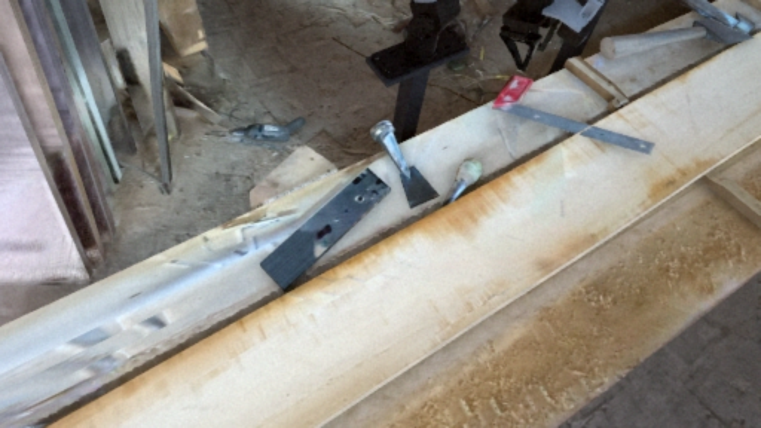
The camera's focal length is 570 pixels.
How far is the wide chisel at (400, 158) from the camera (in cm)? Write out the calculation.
Real size ≈ 17.5 cm
Endpoints: (381, 122), (424, 201)
Size in the image = √((424 − 381)² + (201 − 122)²) = 90 px
Depth = focal length × real size ÷ size in the image = 570 × 17.5 ÷ 90 = 110.8 cm
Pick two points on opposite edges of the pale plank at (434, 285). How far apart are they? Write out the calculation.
Real size ≈ 19.6 cm
Endpoints: (403, 228), (461, 334)
Size in the image = √((461 − 403)² + (334 − 228)²) = 121 px
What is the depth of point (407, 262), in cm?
90.8
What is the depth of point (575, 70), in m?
1.233
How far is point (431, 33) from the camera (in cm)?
106.2
